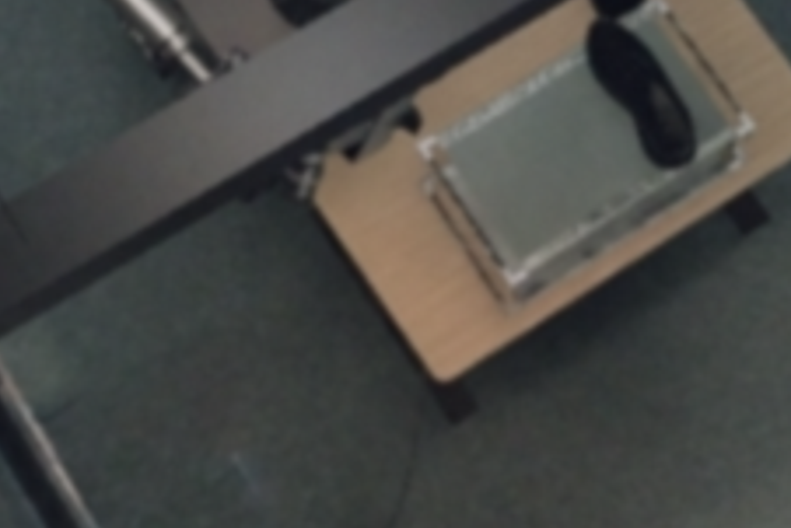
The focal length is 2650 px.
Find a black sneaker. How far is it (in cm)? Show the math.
Pixel: (666, 134)
Edge pixels: (595, 21), (688, 163)
Size in the image = sqrt((688 - 595)^2 + (163 - 21)^2) = 170 px
Real size: about 27.4 cm
Depth = focal length * real size / size in the image = 2650 * 27.4 / 170 = 427.1 cm
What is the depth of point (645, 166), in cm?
422.6
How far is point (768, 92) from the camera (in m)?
4.461
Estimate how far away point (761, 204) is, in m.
5.014
